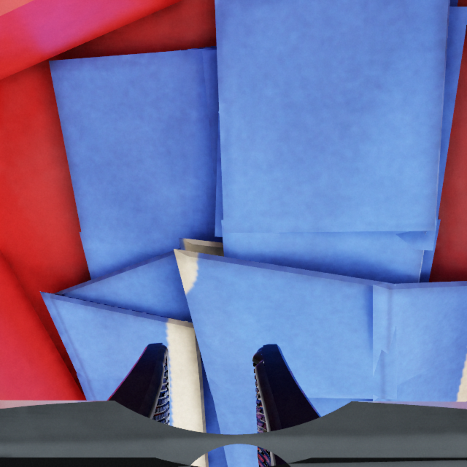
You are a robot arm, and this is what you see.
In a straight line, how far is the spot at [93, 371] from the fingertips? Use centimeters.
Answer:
11.5 cm
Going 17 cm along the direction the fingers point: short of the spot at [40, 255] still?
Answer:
no
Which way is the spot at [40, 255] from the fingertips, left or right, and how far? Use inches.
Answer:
left 3.6 in
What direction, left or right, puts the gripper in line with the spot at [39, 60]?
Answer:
left
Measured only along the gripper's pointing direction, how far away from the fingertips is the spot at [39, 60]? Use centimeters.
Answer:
9.0 cm
